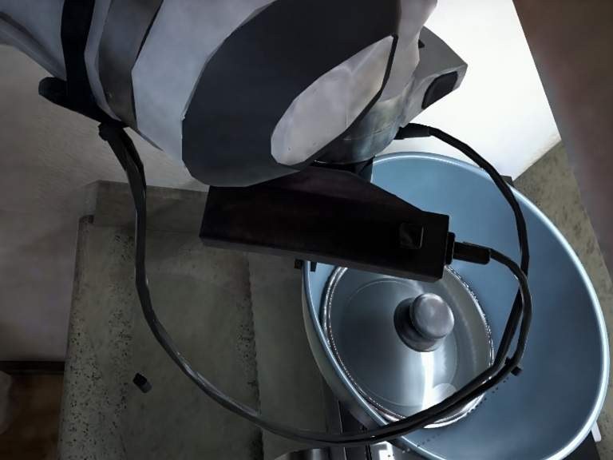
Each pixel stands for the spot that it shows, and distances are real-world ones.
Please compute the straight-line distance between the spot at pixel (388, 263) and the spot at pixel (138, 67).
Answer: It's about 167 mm.
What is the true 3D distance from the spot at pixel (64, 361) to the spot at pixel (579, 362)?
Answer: Looks like 1313 mm.
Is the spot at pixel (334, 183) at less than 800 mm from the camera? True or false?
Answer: true
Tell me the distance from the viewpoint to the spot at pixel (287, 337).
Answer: About 732 mm.
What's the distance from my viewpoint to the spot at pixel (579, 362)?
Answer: The spot at pixel (579, 362) sits about 558 mm away.
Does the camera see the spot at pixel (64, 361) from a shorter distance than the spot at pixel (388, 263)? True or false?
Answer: false
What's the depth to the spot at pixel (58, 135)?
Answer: Estimated at 736 mm.
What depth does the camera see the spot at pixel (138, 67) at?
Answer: Depth: 210 mm.
